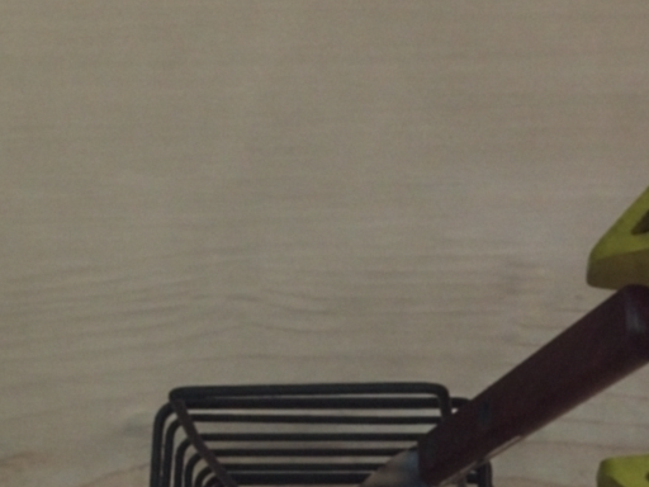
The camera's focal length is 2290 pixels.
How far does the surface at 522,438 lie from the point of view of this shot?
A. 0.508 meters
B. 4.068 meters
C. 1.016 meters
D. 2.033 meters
A
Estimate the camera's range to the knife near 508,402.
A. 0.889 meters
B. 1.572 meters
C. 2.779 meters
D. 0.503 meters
D
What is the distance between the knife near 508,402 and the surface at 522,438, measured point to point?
0.010 meters
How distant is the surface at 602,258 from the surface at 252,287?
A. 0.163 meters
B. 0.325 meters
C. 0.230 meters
C
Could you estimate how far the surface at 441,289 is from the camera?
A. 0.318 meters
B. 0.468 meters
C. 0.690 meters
C
